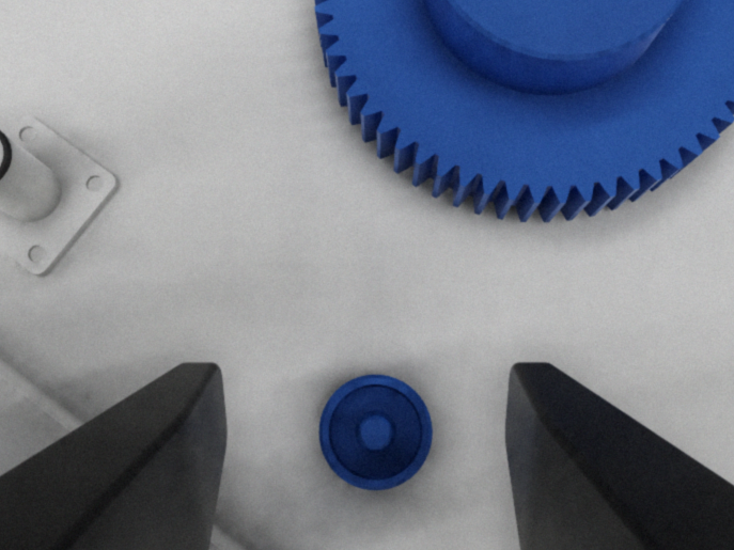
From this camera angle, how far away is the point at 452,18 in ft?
0.311

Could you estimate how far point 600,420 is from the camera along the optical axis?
0.218ft

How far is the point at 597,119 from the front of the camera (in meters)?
0.100

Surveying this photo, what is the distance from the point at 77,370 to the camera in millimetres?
105

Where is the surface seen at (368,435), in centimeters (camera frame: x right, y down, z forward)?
(0.0, 1.7, 8.1)

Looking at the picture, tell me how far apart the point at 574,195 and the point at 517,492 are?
0.136 ft

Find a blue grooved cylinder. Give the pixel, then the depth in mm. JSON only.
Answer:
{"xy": [354, 428], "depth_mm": 90}

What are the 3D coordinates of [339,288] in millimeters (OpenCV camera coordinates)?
(-4, 2, 107)

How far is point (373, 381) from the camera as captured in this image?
89 millimetres

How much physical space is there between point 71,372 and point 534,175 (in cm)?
6.8

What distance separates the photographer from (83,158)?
109 millimetres

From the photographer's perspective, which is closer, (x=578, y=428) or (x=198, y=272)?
(x=578, y=428)

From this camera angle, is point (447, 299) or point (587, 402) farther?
point (447, 299)

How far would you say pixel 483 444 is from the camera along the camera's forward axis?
0.102 m

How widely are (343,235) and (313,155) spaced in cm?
1.3

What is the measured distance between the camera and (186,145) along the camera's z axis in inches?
4.36

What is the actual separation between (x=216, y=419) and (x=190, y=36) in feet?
0.201
